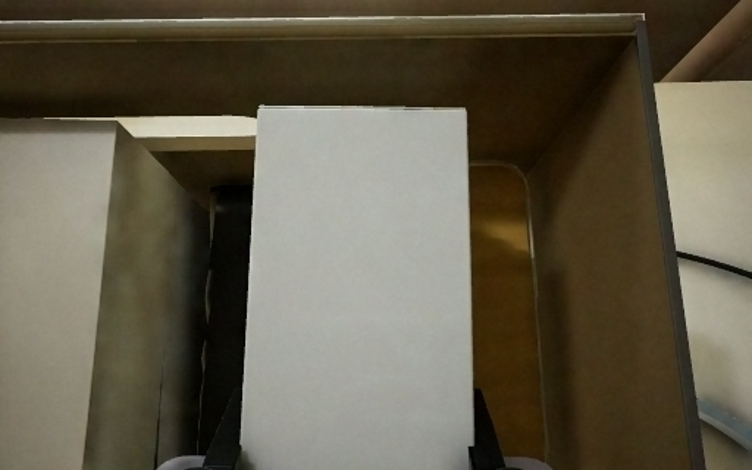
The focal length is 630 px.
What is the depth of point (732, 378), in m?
0.405
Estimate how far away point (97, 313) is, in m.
0.184
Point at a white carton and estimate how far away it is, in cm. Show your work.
Position in the image: (391, 370)
Endpoints: (248, 287), (471, 287)
Apparent size = 471 − 248 = 223 px
Real size ≈ 5.3 cm
Distance from the camera = focal length × real size / apparent size = 630 × 5.3 / 223 = 15.0 cm
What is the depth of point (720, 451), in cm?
39.6
